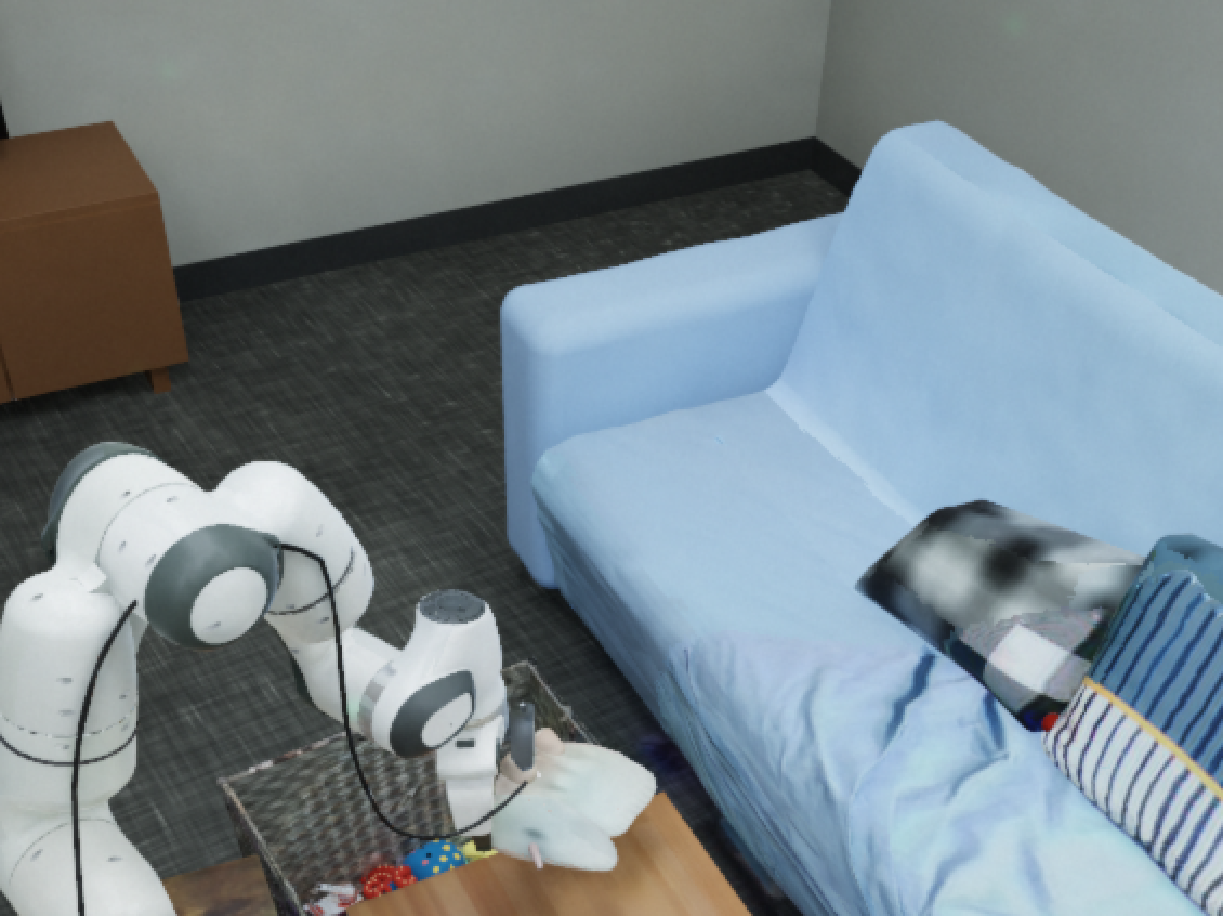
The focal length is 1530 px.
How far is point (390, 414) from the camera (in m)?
3.552
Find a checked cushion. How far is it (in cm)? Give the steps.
Position in the image: (1011, 594)
Endpoints: (951, 660), (1044, 519)
Apparent size = sqrt((1044 - 951)^2 + (660 - 519)^2) = 169 px
True size ≈ 24.6 cm
Distance from the camera = focal length * true size / apparent size = 1530 * 24.6 / 169 = 222.7 cm
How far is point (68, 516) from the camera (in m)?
1.224
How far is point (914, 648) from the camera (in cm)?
234.7
